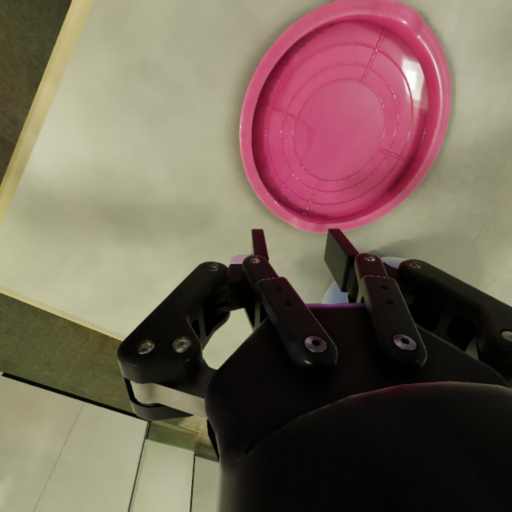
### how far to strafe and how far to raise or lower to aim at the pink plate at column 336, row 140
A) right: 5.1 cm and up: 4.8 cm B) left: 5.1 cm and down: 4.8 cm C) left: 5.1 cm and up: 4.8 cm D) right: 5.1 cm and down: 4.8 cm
A) right: 5.1 cm and up: 4.8 cm

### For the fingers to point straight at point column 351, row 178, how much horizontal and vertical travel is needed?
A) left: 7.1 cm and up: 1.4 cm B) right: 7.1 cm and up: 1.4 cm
B) right: 7.1 cm and up: 1.4 cm

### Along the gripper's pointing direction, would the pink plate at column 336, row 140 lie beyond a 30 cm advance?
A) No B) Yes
A) No

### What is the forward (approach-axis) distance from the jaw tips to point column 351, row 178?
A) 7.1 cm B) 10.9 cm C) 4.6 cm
B) 10.9 cm

